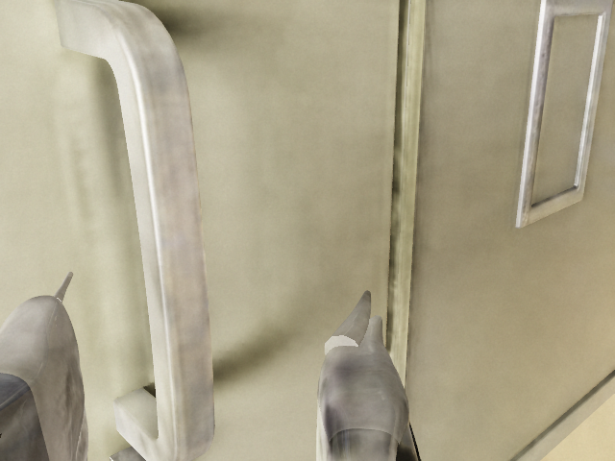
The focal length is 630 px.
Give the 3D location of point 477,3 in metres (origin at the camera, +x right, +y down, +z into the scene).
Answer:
(0.054, -0.072, 0.200)

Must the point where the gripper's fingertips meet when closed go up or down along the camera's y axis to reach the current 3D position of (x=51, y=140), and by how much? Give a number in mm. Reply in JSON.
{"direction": "up", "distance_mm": 33}

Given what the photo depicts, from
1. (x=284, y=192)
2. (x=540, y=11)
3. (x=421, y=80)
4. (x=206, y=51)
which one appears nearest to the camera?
(x=206, y=51)

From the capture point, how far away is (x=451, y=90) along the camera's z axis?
0.666 ft

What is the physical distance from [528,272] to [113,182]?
20.0 centimetres

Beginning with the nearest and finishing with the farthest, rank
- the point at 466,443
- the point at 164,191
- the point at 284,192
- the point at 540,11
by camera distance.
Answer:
the point at 164,191 → the point at 284,192 → the point at 540,11 → the point at 466,443

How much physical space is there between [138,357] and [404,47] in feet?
0.368

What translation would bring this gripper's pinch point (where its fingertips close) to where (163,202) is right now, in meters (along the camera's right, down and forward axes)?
(-0.010, -0.020, 0.006)

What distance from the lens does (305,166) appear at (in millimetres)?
166

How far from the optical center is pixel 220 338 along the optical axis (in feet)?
0.531

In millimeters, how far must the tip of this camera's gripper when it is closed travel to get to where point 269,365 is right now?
83

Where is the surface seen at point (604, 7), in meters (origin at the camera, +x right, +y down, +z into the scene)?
(0.120, -0.090, 0.253)

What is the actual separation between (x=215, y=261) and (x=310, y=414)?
0.069 metres

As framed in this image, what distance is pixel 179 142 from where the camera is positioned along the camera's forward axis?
0.336 feet

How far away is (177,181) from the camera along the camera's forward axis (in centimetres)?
10.4

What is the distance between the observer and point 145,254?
10.9cm

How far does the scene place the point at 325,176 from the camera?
172mm

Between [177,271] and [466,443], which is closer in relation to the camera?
[177,271]

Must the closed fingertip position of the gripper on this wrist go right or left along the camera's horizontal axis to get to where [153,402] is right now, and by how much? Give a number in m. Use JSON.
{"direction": "left", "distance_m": 0.022}

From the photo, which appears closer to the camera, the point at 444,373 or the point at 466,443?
the point at 444,373

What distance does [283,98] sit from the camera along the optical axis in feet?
0.508

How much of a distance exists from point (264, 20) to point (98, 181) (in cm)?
5.3

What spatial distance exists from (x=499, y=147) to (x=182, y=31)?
5.49 inches

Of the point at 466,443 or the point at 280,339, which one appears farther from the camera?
the point at 466,443

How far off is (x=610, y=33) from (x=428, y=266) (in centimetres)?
13.8

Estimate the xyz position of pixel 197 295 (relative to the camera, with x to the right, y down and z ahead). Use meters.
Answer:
(-0.020, 0.012, 0.112)

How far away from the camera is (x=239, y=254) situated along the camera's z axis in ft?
0.521
